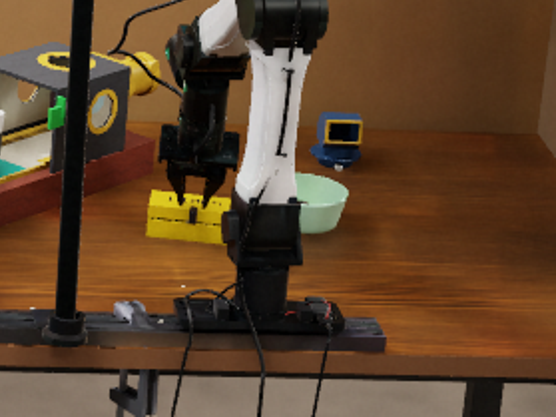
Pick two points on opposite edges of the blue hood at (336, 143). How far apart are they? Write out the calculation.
Physical span ≈ 8.3 cm
Endpoints: (336, 112), (336, 171)
Span in the image = 171 - 112 = 59 px
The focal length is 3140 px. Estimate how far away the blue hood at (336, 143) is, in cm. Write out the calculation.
Depth = focal length × physical span / span in the image = 3140 × 8.3 / 59 = 441.7 cm
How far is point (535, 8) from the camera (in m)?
4.50
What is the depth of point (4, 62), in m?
4.18
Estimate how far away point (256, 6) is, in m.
3.63
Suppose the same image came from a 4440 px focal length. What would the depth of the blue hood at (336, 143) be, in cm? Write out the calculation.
Depth = focal length × physical span / span in the image = 4440 × 8.3 / 59 = 624.6 cm
